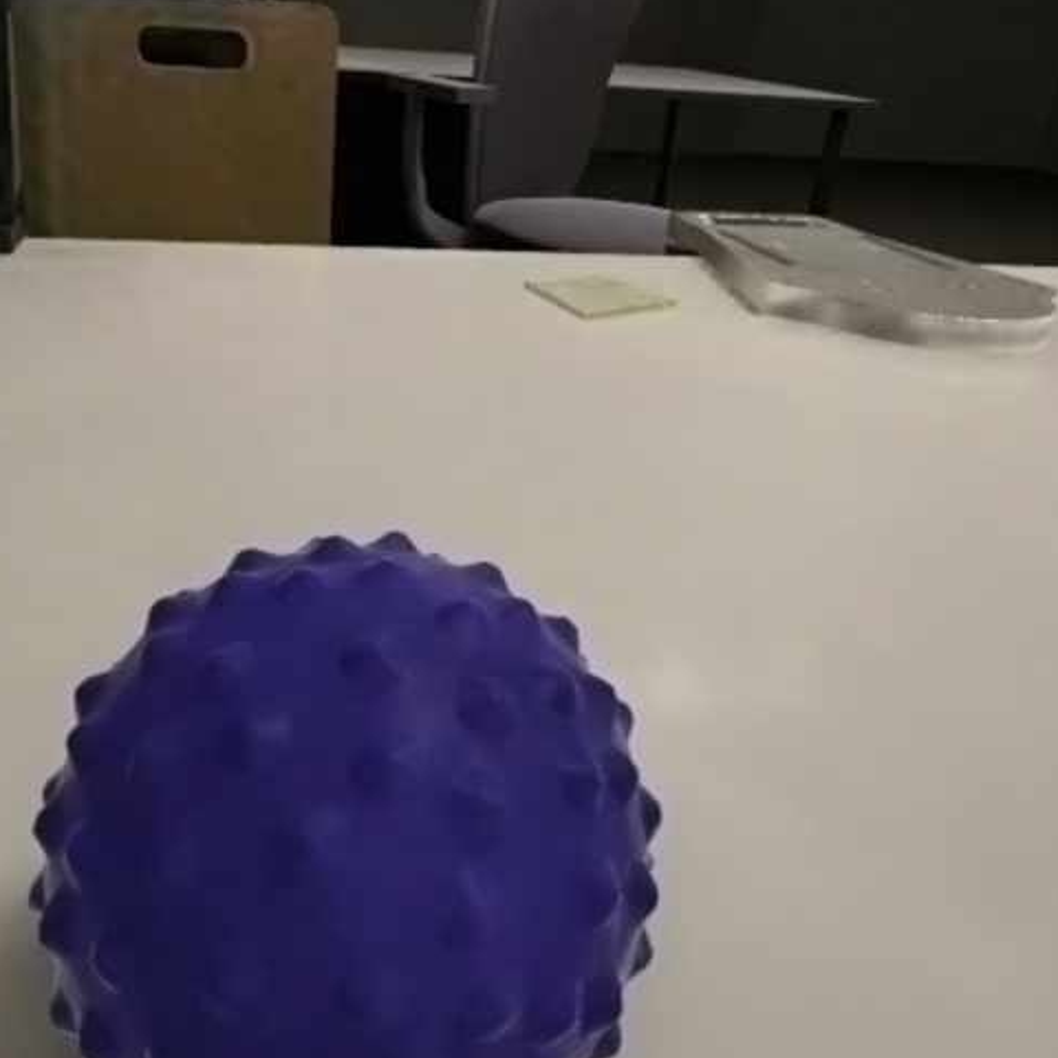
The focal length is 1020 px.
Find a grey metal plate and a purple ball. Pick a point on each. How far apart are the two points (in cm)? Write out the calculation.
Grey metal plate: at (761, 252), depth ≈ 65.9 cm
Purple ball: at (380, 867), depth ≈ 10.7 cm
Difference across the image ≈ 28.1 cm
Depth difference = 65.9 − 10.7 = 55.2 cm
Straight-line distance = √(difference across the image² + depth difference²) = √(28.1² + 55.2²) = 61.9 cm
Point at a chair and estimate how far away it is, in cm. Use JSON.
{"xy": [527, 58], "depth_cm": 185.9}
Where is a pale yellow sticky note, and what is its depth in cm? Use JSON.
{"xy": [580, 298], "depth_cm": 58.3}
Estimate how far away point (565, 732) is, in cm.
12.3
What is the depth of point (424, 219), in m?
1.797
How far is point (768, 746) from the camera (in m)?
0.235
